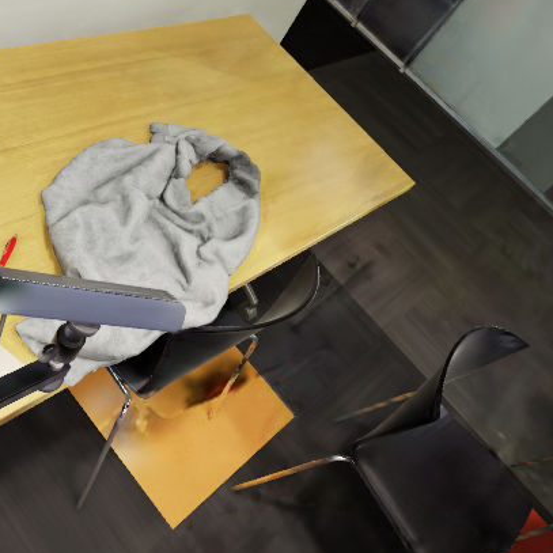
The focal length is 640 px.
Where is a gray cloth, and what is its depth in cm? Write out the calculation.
Location: (120, 196)
Edges: (61, 168), (246, 255)
Apparent size = sqrt((246 - 61)^2 + (255 - 168)^2) = 204 px
Real size: about 41.8 cm
Distance from the camera = focal length * real size / apparent size = 640 * 41.8 / 204 = 131.1 cm
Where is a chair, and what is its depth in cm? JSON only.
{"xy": [165, 362], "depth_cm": 127.8}
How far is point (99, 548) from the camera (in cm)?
166.7
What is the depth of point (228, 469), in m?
1.95
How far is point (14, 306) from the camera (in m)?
0.50
